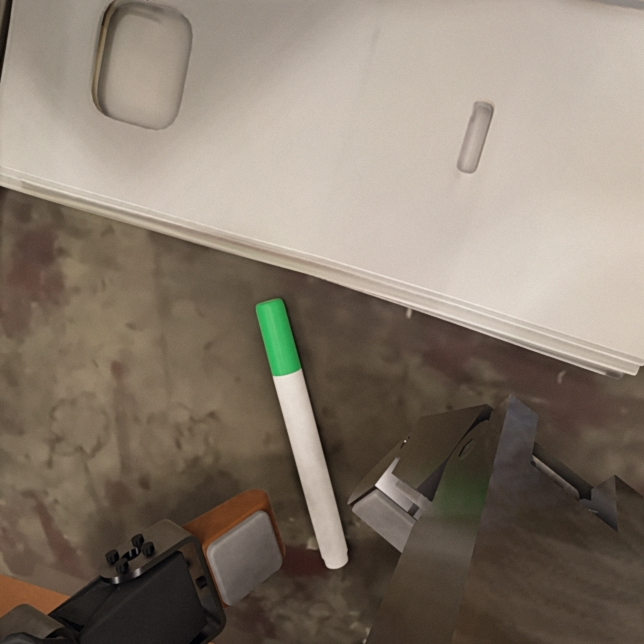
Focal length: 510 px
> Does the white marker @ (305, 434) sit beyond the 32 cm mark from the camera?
no
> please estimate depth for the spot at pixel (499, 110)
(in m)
It's 0.174 m away.
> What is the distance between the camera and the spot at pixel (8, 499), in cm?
Looks like 25.2 cm.
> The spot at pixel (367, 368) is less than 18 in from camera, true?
yes
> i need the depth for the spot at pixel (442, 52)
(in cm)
Around 17.3 cm.
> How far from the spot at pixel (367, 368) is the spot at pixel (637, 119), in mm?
I get 135 mm.
